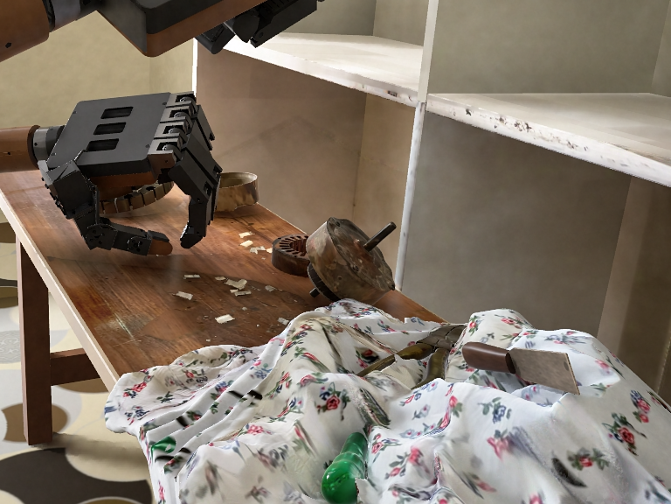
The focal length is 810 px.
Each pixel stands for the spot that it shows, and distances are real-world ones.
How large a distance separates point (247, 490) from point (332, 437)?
93mm

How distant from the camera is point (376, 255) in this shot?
833 mm

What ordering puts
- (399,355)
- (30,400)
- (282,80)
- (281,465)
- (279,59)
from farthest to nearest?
(282,80)
(30,400)
(279,59)
(399,355)
(281,465)

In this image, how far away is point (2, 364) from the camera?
1575mm

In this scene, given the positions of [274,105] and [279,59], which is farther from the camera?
[274,105]

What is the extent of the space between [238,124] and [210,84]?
89 millimetres

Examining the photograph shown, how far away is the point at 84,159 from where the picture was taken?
2.797 feet

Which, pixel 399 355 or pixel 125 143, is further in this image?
pixel 125 143

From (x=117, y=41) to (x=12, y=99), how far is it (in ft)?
1.251

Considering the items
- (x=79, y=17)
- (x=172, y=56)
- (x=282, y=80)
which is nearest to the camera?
(x=79, y=17)

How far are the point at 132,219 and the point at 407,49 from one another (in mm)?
524

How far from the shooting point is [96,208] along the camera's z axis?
841 millimetres

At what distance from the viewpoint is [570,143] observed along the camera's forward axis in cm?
66.7

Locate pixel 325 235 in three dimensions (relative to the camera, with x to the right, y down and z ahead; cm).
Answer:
(-1.0, -1.6, 78.8)

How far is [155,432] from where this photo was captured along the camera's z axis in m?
0.545

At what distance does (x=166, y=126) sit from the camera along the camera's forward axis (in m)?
0.871

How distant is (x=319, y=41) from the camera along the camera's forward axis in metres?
1.286

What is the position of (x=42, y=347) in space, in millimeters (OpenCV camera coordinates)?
(-469, 153, 1281)

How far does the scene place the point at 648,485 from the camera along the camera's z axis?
451mm

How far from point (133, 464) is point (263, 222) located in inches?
19.97

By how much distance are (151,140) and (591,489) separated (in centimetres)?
58.0

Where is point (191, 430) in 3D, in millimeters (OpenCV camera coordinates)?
(-96, 119, 542)

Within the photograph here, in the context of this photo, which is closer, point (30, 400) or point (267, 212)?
point (267, 212)
